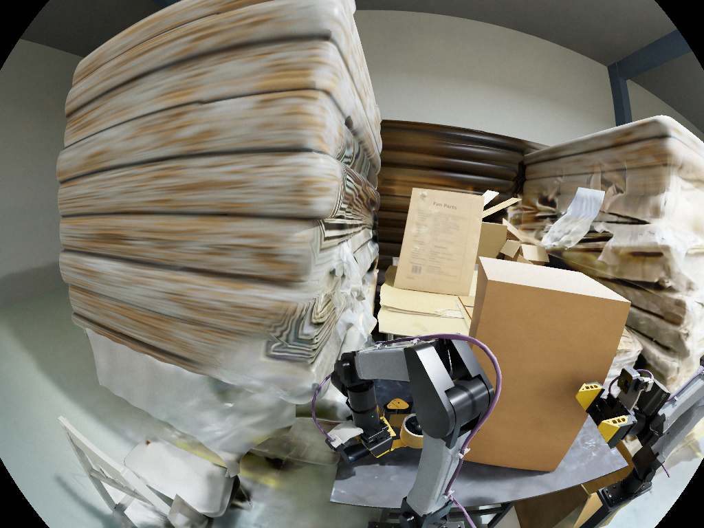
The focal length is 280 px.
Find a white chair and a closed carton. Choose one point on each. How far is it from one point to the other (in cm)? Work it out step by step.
White chair: pixel (192, 480), depth ≈ 67.1 cm
Closed carton: pixel (445, 240), depth ≈ 132.4 cm
Offset in the image plane ≈ 138.9 cm
Depth offset = 132.4 - 67.1 = 65.3 cm
Distance = √(offset in the image plane² + depth offset²) = √(138.9² + 65.3²) = 153.5 cm
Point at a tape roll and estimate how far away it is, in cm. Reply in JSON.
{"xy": [401, 419], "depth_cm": 64.3}
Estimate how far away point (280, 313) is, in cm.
60.8
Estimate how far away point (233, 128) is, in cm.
54.1
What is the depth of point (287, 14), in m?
0.460
